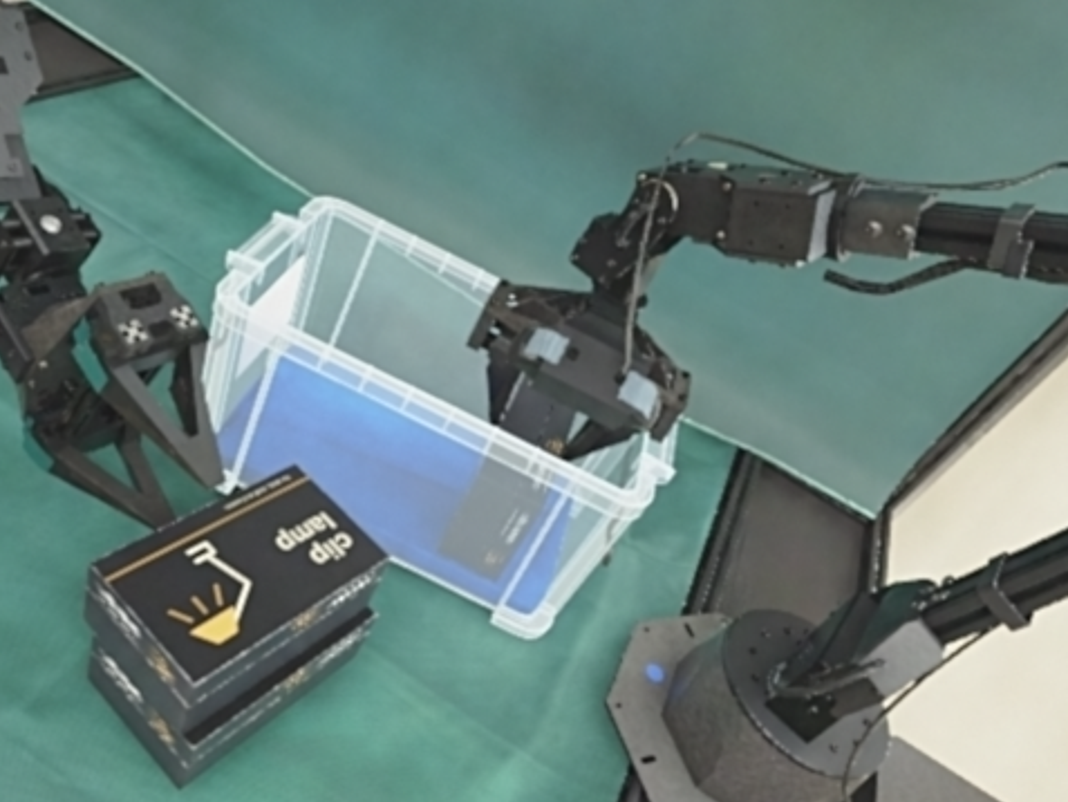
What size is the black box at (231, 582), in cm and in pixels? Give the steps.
True span ≈ 14.8 cm
Edges: (119, 661), (340, 507)
Span in the image = √((340 - 119)² + (661 - 507)²) = 269 px
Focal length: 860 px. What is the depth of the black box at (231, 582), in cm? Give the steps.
Distance = focal length · true span / span in the image = 860 · 14.8 / 269 = 47.3 cm
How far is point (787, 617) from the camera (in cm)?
61.0
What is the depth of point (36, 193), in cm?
49.6
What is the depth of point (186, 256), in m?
0.820
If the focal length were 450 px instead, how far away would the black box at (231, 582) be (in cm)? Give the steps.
Distance = focal length · true span / span in the image = 450 · 14.8 / 269 = 24.8 cm
